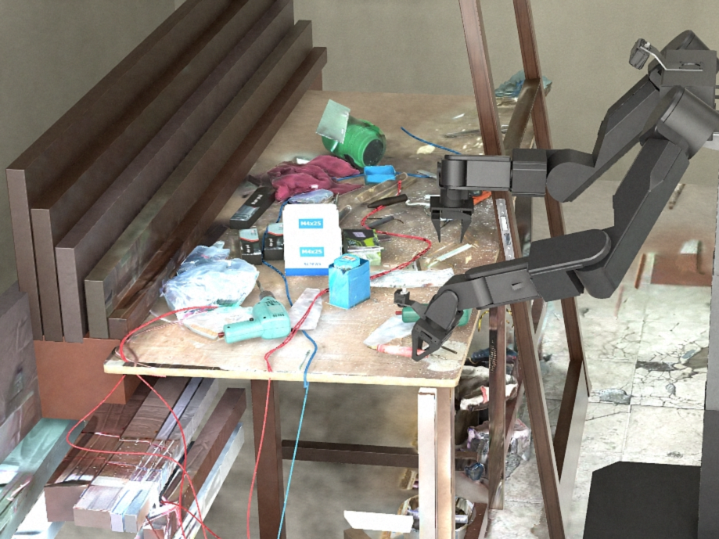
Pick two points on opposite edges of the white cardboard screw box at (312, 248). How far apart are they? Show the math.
Real size ≈ 16.9 cm
Endpoints: (311, 204), (313, 275)
Size in the image = √((313 − 311)² + (275 − 204)²) = 71 px
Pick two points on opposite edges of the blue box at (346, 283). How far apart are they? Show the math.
Real size ≈ 9.4 cm
Endpoints: (328, 283), (370, 283)
Size in the image = 370 − 328 = 42 px
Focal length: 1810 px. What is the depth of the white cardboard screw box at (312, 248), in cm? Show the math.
Distance = focal length × real size ÷ size in the image = 1810 × 16.9 ÷ 71 = 430.8 cm
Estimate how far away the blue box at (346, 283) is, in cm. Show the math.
Distance = focal length × real size ÷ size in the image = 1810 × 9.4 ÷ 42 = 405.1 cm
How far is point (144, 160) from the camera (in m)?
4.252
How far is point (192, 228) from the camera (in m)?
4.277
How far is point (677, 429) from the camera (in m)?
5.187
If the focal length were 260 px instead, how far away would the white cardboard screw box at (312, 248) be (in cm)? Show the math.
Distance = focal length × real size ÷ size in the image = 260 × 16.9 ÷ 71 = 61.9 cm
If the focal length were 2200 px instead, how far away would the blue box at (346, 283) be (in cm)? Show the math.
Distance = focal length × real size ÷ size in the image = 2200 × 9.4 ÷ 42 = 492.4 cm
